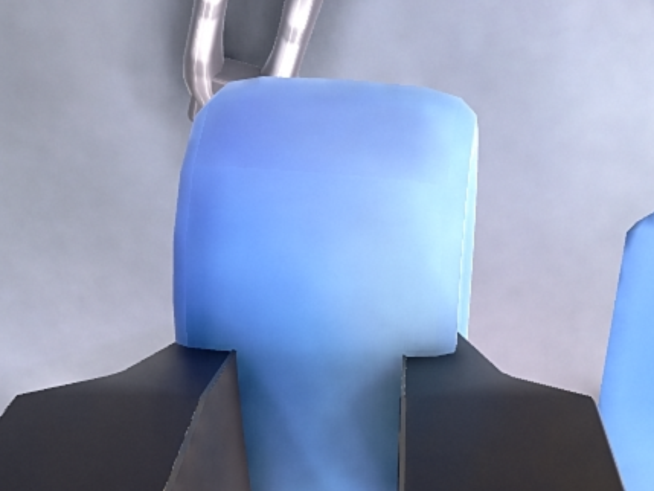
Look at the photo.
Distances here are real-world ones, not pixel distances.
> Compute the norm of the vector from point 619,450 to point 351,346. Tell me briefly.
Straight-line distance, point 619,450 to point 351,346: 2.0 in.
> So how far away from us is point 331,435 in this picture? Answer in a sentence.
The distance from the camera to point 331,435 is 3.2 in.
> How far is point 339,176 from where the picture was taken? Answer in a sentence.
Point 339,176 is at a depth of 3.0 in.
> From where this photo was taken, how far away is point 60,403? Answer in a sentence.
The camera is separated from point 60,403 by 2.7 in.
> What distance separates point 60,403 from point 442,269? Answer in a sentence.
The 3D distance between point 60,403 and point 442,269 comes to 1.1 in.
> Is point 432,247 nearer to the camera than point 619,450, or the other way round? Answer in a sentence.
The nearer to the camera, of point 619,450 and point 432,247, is point 432,247.
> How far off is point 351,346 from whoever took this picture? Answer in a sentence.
Looking through the camera, point 351,346 is about 3.1 in away.
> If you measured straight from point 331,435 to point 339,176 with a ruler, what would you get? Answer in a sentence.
The distance from point 331,435 to point 339,176 is 0.8 in.
